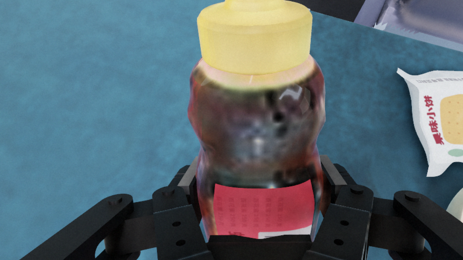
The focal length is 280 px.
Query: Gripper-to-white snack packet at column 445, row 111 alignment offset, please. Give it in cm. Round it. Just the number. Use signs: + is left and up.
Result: -16, 1
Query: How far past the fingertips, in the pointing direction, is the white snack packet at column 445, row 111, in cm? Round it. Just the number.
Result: 10
